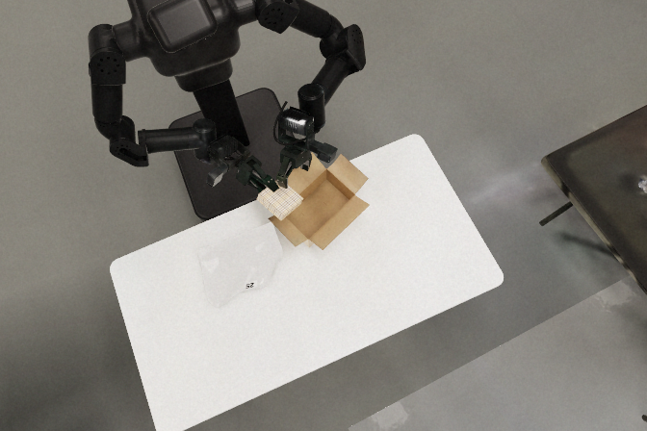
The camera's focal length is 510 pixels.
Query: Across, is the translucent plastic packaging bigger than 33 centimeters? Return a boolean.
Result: false
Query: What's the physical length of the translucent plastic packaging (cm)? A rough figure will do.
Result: That's around 28 centimeters.
